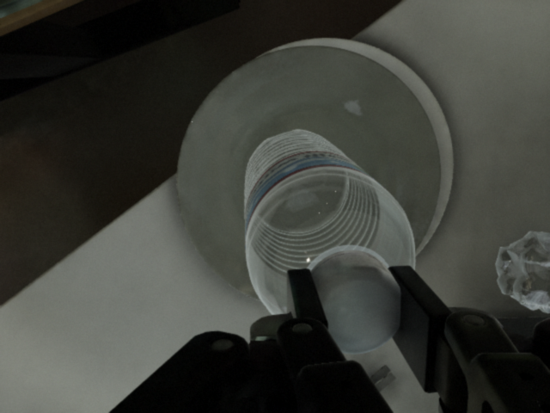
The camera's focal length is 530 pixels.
**From where this photo was taken, how far away is the white plate at (400, 67)? Reply in plain English.**
In this image, the depth of the white plate at (400, 67) is roughly 33.1 centimeters.

**Need the farther of the point at (447, 211) and the point at (278, 162) from the camera. Reply in plain English.**
Comparing how far the point at (447, 211) and the point at (278, 162) are from the camera, the farther is the point at (447, 211).

**Work out how far the point at (67, 207) is from the camera's viewpoint. Reply in plain English.**
The distance between the camera and the point at (67, 207) comes out to 111.5 centimeters.

**Roughly how much farther back than the point at (349, 260) is the point at (34, 44)? Reply in plain English.**
With the point at (349, 260) set to zero depth, the point at (34, 44) sits at 49.9 centimeters.

**Which is further into the scene, the point at (45, 102) or the point at (85, 374)? Reply in plain English.**
Given the point at (45, 102) and the point at (85, 374), the farther one from the lens is the point at (45, 102).

